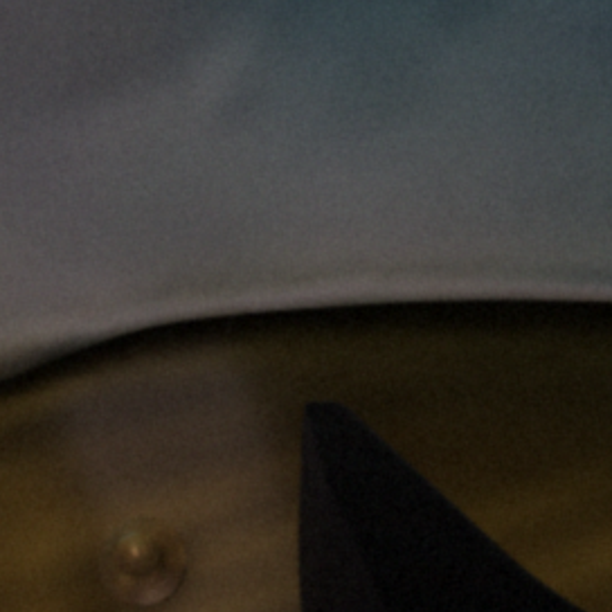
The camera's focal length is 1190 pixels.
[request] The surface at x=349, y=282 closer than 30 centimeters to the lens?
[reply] Yep.
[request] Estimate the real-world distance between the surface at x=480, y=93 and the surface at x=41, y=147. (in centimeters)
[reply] Best guess: 4.5 centimeters.
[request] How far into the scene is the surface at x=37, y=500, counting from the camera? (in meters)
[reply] About 0.121 meters from the camera.
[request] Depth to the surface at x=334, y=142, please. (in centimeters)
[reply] About 11.6 centimeters.
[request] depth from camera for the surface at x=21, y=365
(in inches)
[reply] Estimated at 4.7 inches.
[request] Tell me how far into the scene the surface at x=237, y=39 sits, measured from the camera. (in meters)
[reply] Looks like 0.120 meters.
